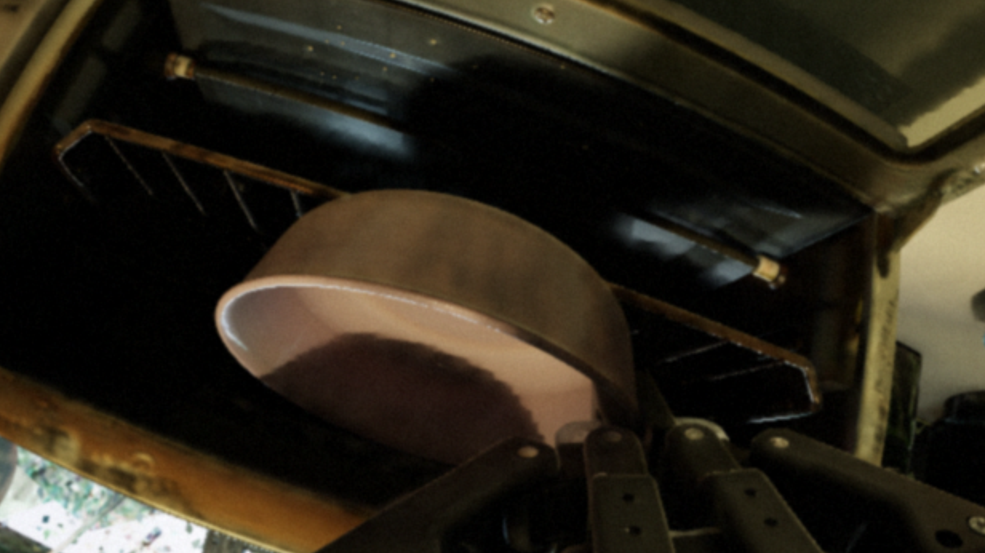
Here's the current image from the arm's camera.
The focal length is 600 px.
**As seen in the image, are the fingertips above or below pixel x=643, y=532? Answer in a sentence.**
The fingertips appear above pixel x=643, y=532 in the image.

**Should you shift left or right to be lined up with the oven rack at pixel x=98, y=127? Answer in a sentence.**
To bring the tool in line with the oven rack at pixel x=98, y=127, nudge it left.

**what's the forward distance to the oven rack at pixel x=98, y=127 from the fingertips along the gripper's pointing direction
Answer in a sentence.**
Along the tool axis, the oven rack at pixel x=98, y=127 sits beyond the tool tip by 2.2 centimeters.

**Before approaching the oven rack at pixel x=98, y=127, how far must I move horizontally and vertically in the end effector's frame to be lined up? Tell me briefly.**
Shift 17.2 centimeters to the left and 9.0 centimeters up.

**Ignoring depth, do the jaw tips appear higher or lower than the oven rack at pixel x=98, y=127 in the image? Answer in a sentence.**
The jaw tips are lower in the image.

